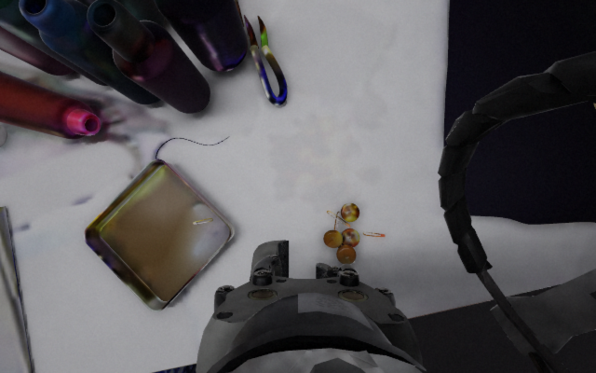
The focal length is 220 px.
Does the red thread cone near (65, 123) sit on the left-hand side of the gripper in this picture? Yes.
Does the thread snips near (272, 59) sit on the left-hand side of the gripper in this picture? Yes.
Does the surface at (355, 222) sit on the left-hand side of the gripper in this picture? No.
Does the surface at (143, 316) sit on the left-hand side of the gripper in this picture? Yes.
